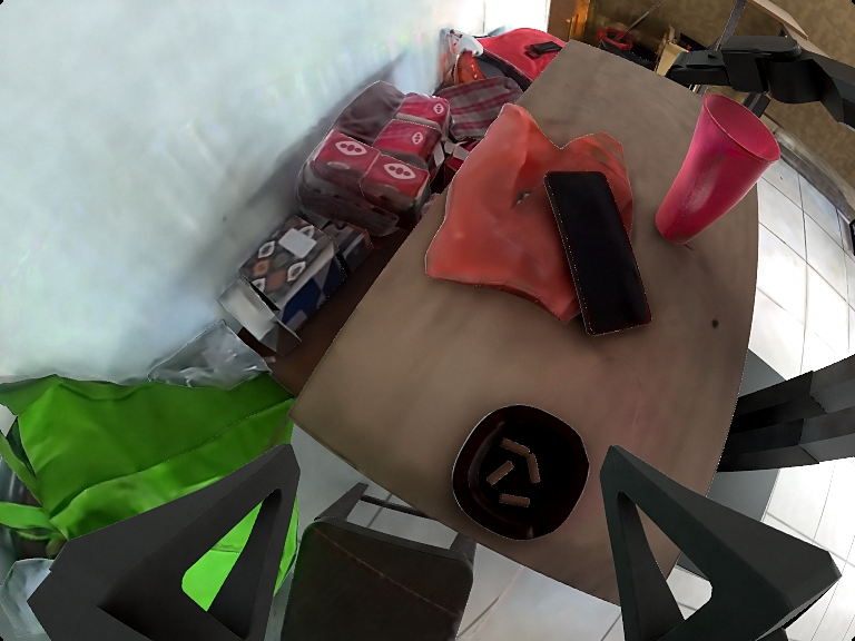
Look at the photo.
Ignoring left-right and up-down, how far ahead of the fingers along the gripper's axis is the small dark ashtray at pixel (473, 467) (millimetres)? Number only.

119

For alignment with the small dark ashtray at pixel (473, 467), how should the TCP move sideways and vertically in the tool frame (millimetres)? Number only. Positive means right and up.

[22, -130]

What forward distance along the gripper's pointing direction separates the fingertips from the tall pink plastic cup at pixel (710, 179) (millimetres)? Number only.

210

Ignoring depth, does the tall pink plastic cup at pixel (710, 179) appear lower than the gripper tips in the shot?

no

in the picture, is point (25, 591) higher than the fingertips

no

